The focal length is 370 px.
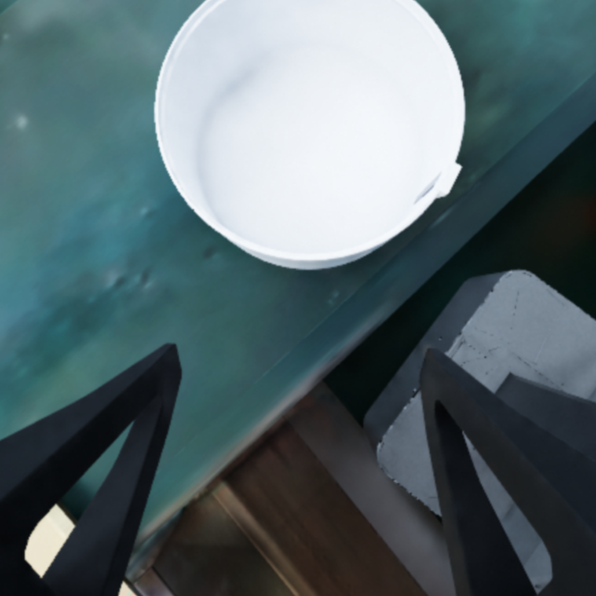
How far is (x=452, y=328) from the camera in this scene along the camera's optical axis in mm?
807

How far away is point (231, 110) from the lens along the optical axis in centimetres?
27.8

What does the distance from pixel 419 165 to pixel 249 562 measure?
0.377 meters

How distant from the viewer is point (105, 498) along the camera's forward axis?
96mm

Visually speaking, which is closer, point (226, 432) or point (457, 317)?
point (226, 432)

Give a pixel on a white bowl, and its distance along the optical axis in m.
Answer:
[248, 121], 0.278 m

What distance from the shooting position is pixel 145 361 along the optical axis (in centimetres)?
10.1

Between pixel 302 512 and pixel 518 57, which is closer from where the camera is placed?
pixel 518 57

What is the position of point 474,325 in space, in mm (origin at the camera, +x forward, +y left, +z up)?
(752, -356, -54)

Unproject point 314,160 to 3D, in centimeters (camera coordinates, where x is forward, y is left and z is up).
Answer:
(27.6, -1.3, 10.4)

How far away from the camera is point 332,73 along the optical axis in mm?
276

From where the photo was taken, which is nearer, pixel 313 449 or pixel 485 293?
pixel 313 449

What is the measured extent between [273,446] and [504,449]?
347mm

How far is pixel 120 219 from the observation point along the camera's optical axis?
0.926ft

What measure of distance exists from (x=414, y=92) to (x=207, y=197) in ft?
0.533

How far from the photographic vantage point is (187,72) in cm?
22.5

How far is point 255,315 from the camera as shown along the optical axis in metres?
0.278

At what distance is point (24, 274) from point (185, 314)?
0.410 ft
